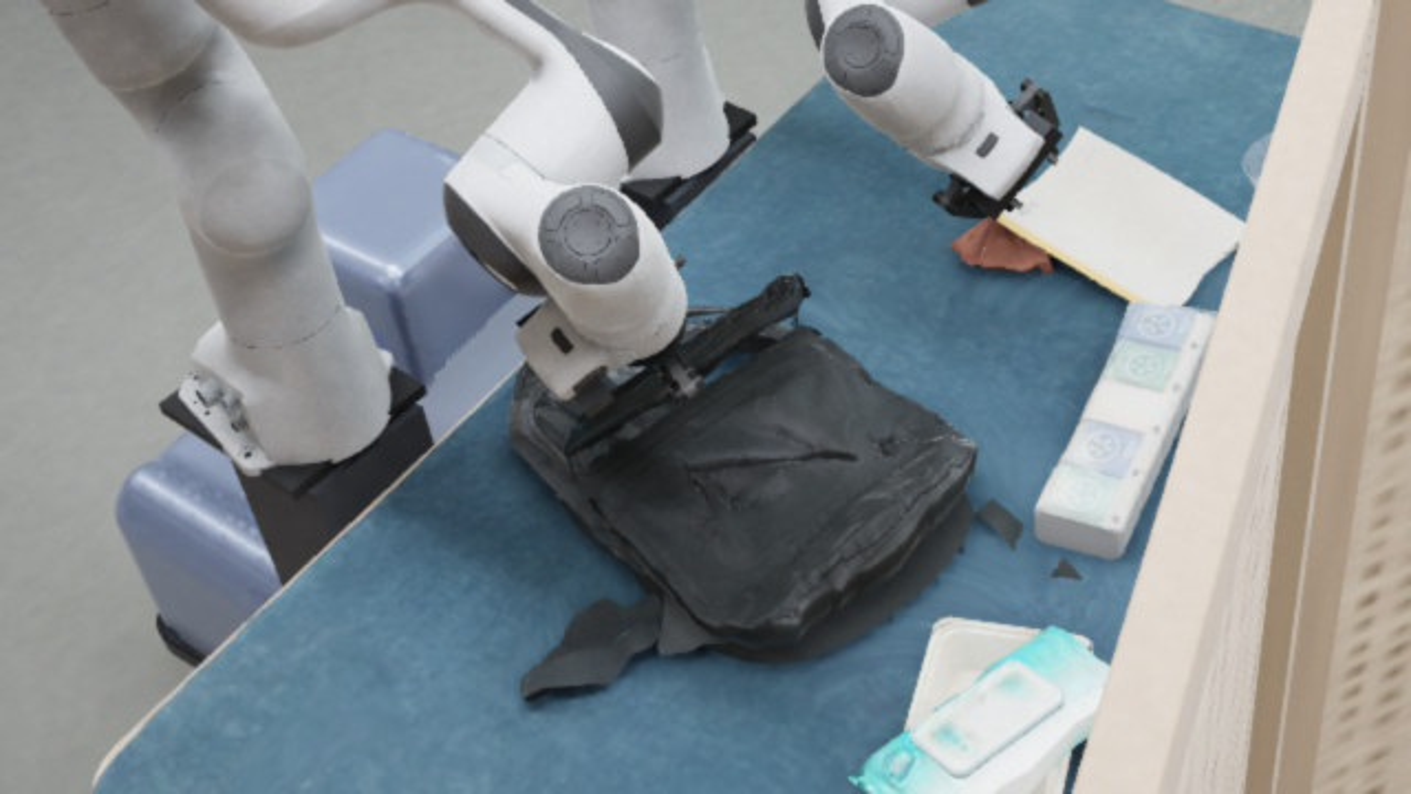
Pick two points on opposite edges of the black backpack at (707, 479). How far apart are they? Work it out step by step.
True size ≈ 36.8 cm
Edges: (560, 501), (972, 441)
Size in the image = √((972 − 560)² + (501 − 441)²) = 416 px
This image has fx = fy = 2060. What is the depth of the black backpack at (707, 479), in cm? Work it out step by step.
Depth = focal length × true size ÷ size in the image = 2060 × 36.8 ÷ 416 = 182.2 cm
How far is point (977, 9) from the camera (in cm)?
233.3
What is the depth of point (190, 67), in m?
1.702
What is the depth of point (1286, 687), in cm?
88.6
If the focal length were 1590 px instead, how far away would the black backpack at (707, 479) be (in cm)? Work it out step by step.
Depth = focal length × true size ÷ size in the image = 1590 × 36.8 ÷ 416 = 140.7 cm
